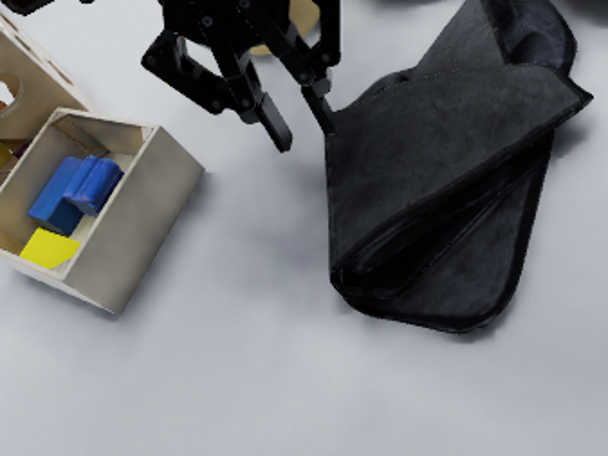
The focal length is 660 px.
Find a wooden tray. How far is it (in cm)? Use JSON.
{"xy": [150, 157], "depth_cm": 48.0}
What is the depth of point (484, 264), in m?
0.38
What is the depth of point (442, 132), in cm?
40.5
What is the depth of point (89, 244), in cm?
44.9
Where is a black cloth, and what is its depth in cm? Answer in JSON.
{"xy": [473, 195], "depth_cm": 39.2}
